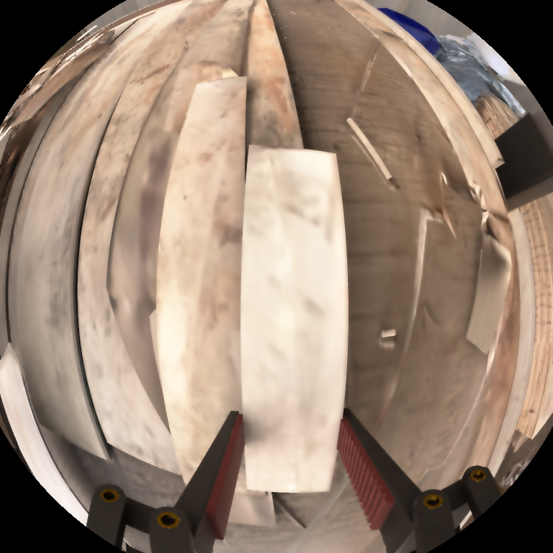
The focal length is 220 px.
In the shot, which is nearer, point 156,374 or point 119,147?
point 156,374

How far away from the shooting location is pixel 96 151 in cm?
14.3

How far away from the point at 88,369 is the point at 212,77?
293mm

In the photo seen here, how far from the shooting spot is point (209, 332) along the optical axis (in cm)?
12.0

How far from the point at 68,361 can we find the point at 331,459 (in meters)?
0.224

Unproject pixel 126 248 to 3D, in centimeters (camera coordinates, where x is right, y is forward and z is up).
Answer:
(-10.5, 12.5, 1.9)

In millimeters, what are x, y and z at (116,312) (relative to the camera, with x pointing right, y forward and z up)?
(-112, 121, -25)

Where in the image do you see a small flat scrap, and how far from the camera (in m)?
[489,312], 0.127 m

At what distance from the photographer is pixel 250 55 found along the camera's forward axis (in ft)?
0.511

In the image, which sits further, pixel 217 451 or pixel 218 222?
pixel 218 222

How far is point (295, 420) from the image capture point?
95mm

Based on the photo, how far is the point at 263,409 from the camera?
97 millimetres

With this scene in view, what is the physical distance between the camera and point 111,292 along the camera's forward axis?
12.2 cm

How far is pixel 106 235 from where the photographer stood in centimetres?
13.7

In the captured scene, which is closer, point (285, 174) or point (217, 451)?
point (217, 451)

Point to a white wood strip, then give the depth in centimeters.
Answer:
(293, 320), 9.8 centimeters

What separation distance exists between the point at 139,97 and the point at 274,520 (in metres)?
0.451

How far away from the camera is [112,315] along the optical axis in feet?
0.424

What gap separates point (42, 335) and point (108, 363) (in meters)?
0.104
